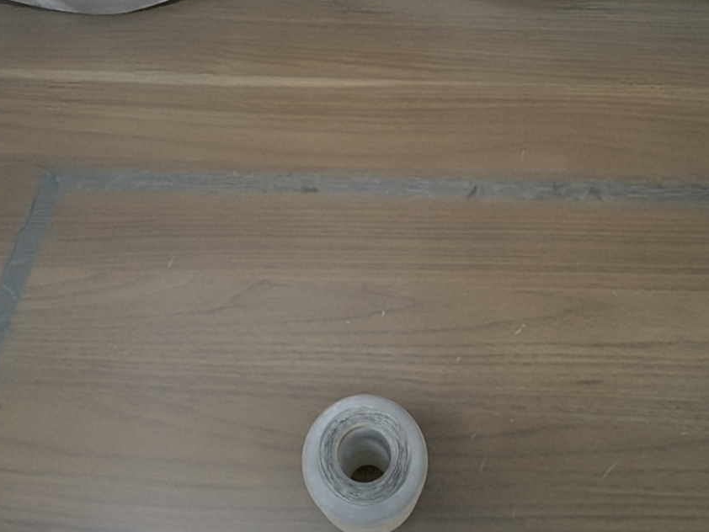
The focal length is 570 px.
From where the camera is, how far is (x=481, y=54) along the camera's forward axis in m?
0.45

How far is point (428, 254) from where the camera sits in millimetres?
368

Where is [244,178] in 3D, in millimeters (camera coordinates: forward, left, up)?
(401, 78, 62)

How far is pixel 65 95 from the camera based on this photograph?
17.47 inches

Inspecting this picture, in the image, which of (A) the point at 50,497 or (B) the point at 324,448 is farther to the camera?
(A) the point at 50,497

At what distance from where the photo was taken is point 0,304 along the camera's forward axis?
36.3 cm

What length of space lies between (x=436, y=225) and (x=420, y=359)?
0.09 m

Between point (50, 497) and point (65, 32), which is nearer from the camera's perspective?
point (50, 497)

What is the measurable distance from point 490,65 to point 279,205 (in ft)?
0.68

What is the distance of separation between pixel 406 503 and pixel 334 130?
283mm

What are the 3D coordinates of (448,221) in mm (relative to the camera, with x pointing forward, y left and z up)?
(379, -63, 30)

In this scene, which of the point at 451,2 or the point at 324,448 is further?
the point at 451,2

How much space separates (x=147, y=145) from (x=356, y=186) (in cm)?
15.9

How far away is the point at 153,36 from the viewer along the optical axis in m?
0.47

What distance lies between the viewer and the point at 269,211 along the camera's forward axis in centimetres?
38.8

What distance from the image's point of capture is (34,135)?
426 millimetres

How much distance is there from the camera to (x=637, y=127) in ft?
1.34
